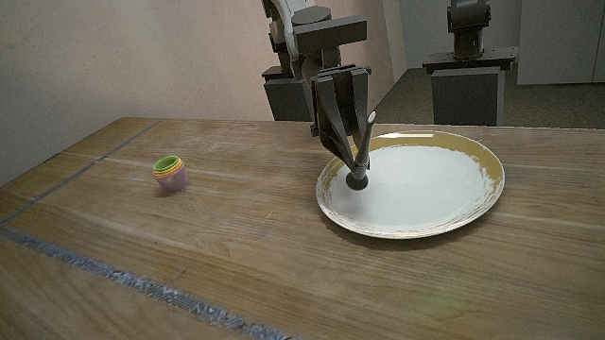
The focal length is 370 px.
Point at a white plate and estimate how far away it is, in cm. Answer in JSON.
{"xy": [439, 189], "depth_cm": 51.9}
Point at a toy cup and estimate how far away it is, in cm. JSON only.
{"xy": [163, 166], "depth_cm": 71.4}
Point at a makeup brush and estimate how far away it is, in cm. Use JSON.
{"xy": [353, 179], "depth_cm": 48.8}
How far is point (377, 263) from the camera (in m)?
0.441
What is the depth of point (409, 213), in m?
0.492
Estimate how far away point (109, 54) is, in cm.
116.6
